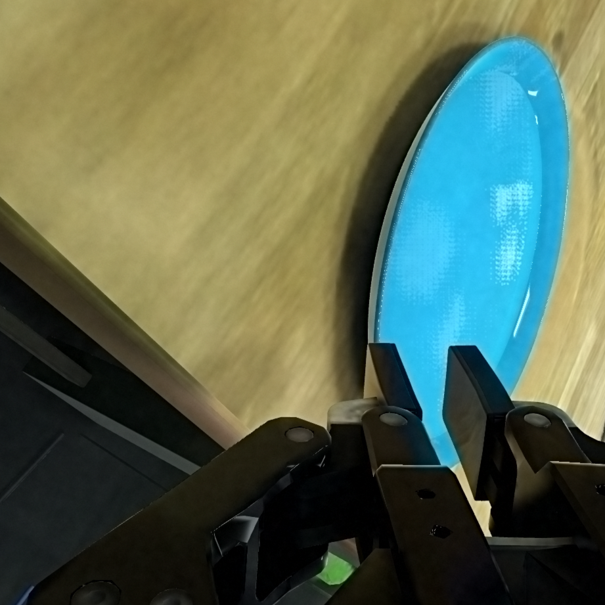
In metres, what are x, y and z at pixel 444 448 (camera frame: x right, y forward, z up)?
(0.062, 0.291, -0.064)

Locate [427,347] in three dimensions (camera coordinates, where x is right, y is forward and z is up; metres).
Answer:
(0.050, 0.262, -0.018)

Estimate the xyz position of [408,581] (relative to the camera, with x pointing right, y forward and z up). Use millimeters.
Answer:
(13, 80, -34)

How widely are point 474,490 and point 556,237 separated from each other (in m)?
0.23

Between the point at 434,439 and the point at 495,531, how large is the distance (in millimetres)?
159

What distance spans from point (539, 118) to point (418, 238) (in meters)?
0.11

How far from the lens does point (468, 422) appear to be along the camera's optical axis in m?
0.15

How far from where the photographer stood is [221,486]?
0.341ft

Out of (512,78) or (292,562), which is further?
(512,78)

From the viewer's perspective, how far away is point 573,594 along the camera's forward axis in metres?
0.09

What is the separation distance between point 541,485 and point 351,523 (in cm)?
3.5

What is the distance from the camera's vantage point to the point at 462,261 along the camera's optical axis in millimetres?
268

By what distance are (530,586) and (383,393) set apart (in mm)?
57

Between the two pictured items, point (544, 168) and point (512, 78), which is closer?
point (512, 78)

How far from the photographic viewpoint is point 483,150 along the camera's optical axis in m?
0.26

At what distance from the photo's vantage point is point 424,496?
0.318ft

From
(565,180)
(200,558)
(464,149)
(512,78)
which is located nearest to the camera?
(200,558)

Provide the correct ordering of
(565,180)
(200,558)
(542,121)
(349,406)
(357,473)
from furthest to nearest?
(565,180), (542,121), (349,406), (357,473), (200,558)

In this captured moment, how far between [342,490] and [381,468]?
2.0cm

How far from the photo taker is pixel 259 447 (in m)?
0.12

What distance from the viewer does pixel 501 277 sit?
30.9cm

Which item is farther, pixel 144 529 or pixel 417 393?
pixel 417 393

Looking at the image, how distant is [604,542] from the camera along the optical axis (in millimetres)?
86
